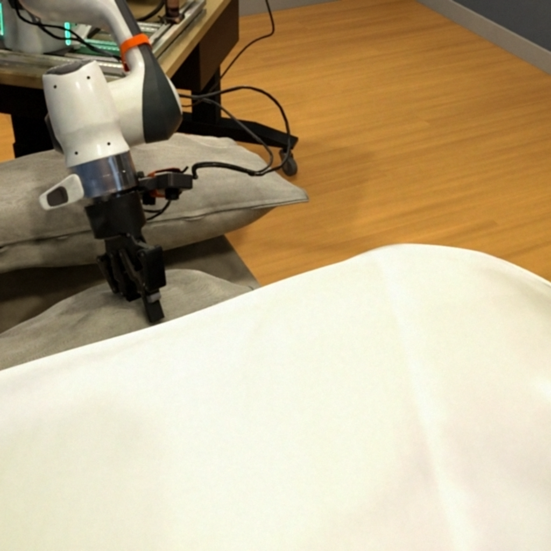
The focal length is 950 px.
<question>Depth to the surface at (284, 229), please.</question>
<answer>Approx. 9.1 feet</answer>
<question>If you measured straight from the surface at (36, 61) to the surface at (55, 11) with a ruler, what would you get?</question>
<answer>Approx. 1.8 feet</answer>
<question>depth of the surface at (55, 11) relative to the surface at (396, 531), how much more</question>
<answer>Approx. 1.9 feet</answer>
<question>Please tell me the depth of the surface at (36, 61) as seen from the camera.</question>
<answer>Approx. 6.1 feet</answer>
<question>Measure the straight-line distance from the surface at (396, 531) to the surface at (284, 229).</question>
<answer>Approx. 6.7 feet</answer>
